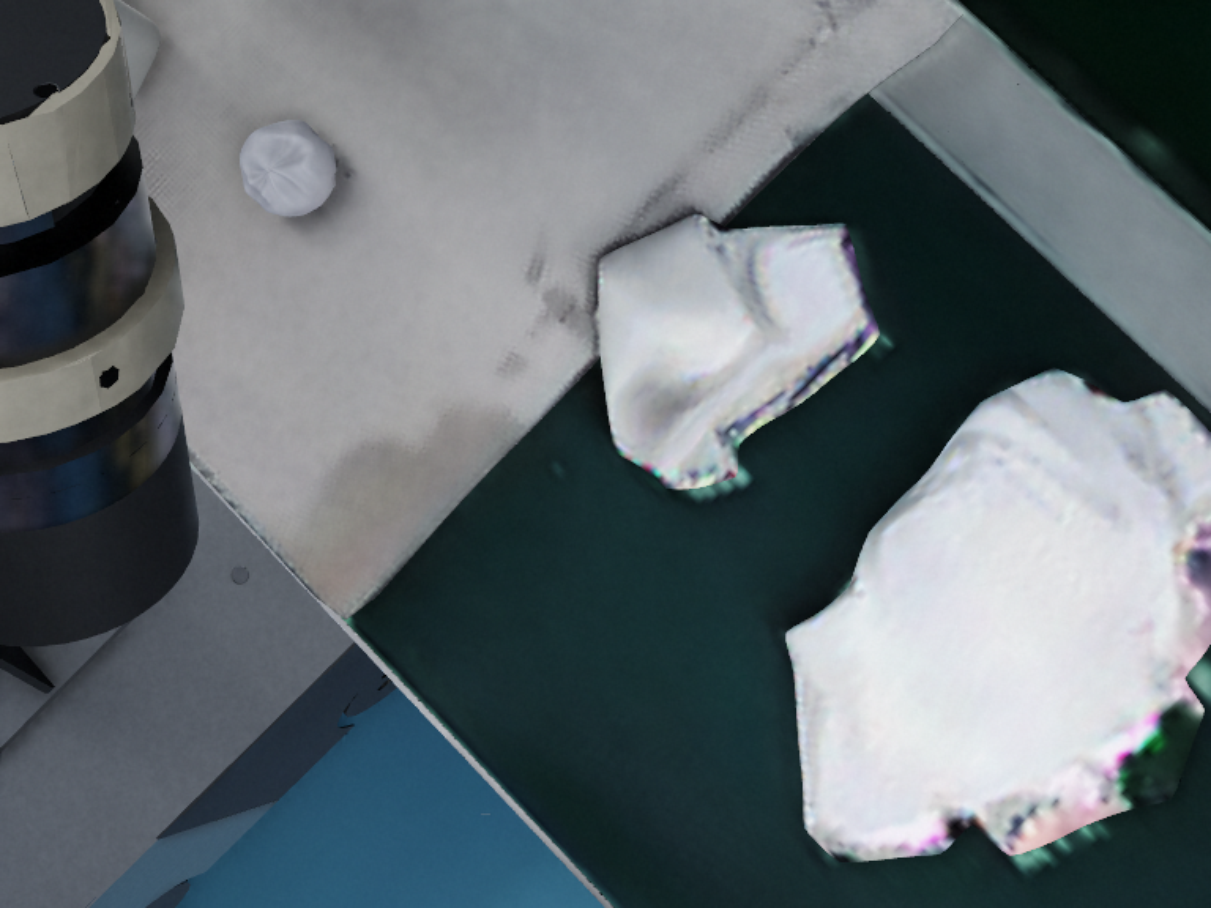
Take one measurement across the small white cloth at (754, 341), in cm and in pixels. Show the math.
Actual size ~ 11.2 cm
Edge pixels: (600, 364), (876, 324)
Size in the image = sqrt((876 - 600)**2 + (364 - 324)**2) = 279 px
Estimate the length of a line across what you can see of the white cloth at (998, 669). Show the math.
Actual size ~ 17.7 cm
Edge pixels: (998, 392), (998, 847)
Size in the image = 847 - 392 = 455 px
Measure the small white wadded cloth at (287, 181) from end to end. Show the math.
Actual size ~ 3.9 cm
Edge pixels: (287, 119), (287, 215)
Size in the image = 215 - 119 = 96 px
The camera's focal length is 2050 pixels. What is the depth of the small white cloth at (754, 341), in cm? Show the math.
Distance = focal length * actual size / size in the image = 2050 * 11.2 / 279 = 82.3 cm
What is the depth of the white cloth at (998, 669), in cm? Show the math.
Distance = focal length * actual size / size in the image = 2050 * 17.7 / 455 = 79.7 cm
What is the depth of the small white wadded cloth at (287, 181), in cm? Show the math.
Distance = focal length * actual size / size in the image = 2050 * 3.9 / 96 = 83.3 cm
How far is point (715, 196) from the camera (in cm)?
83.6
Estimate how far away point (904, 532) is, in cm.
80.4
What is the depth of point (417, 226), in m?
0.859
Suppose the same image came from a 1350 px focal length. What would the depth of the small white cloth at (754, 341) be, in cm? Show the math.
Distance = focal length * actual size / size in the image = 1350 * 11.2 / 279 = 54.2 cm
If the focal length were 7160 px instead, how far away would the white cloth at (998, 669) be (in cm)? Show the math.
Distance = focal length * actual size / size in the image = 7160 * 17.7 / 455 = 278.5 cm
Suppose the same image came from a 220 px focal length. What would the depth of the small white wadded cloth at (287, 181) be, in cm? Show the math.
Distance = focal length * actual size / size in the image = 220 * 3.9 / 96 = 8.9 cm
